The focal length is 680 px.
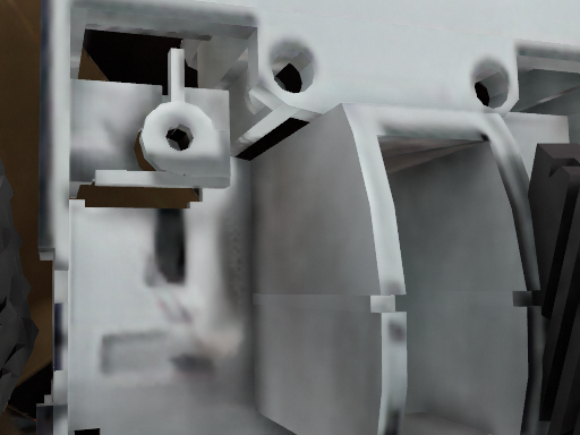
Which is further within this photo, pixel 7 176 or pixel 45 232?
pixel 7 176

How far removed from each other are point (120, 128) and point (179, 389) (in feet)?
0.120

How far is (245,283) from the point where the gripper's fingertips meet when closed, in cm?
2.7

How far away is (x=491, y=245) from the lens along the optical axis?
70 mm

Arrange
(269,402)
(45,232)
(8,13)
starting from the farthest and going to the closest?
(8,13) → (269,402) → (45,232)

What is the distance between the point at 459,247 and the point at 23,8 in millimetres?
177

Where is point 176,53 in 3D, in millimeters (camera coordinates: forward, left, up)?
(74, 12, 18)

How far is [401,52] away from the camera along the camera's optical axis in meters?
0.076

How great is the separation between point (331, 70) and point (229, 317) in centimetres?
3.9

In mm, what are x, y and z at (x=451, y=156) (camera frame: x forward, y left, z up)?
(77, -18, 7)

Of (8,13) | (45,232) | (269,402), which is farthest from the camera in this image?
(8,13)

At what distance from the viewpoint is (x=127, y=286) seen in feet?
0.297

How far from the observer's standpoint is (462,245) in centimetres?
7.4

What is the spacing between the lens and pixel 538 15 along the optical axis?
3.31 inches

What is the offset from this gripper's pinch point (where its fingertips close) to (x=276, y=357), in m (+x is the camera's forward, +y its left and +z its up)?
(0.016, 0.001, -0.014)

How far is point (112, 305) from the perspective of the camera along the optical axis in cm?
9.0

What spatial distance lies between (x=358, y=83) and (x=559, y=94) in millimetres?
41

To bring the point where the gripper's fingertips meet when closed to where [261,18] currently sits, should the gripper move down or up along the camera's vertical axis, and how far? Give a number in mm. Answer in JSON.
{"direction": "up", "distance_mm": 24}

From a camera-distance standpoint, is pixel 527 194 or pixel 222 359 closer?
pixel 527 194

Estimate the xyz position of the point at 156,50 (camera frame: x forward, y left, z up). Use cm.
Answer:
(60.2, 11.8, 14.8)

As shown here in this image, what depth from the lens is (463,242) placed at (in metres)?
0.074

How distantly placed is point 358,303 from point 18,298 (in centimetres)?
3.3

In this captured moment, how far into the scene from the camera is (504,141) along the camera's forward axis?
0.233ft

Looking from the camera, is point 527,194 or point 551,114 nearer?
point 527,194

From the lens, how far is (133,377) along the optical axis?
0.294 ft

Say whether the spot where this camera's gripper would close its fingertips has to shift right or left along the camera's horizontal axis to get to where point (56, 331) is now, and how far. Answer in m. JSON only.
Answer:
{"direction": "left", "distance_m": 0.020}

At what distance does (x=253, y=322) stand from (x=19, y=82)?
0.500 ft
